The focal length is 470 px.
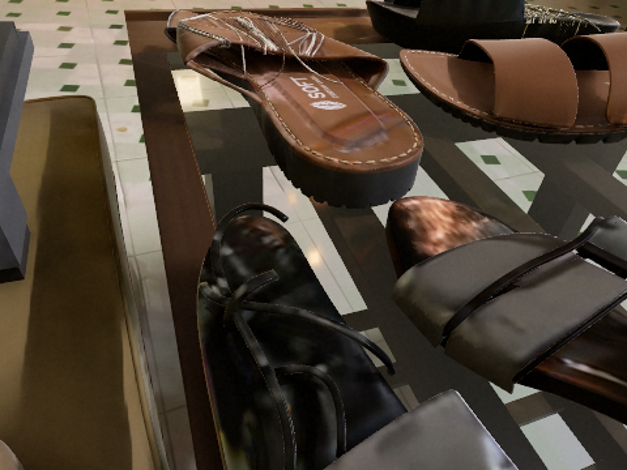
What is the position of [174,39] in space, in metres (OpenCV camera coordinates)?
(-0.095, -0.133, 0.325)

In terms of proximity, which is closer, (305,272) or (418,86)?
(305,272)

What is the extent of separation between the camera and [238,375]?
0.455ft

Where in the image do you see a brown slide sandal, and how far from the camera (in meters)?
(564, 85), 0.282 meters

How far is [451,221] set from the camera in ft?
0.700

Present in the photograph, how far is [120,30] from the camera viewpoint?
5.144 ft

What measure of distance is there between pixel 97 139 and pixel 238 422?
39.2 cm

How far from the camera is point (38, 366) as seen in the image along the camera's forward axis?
0.878ft

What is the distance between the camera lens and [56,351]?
27.5cm

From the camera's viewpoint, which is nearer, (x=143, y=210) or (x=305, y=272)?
(x=305, y=272)

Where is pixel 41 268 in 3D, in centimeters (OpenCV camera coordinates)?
(-18.1, 2.2, 32.2)

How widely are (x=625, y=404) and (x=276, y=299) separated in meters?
0.105

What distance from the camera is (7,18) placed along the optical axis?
1.567 m

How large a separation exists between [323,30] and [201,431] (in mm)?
384

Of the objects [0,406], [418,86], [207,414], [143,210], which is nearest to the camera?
[207,414]

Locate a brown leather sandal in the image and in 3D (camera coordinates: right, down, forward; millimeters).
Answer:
(365, 131), at (27, -55, 246)

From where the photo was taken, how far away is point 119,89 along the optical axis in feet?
4.121

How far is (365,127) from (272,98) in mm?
64

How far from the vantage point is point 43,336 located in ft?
0.926
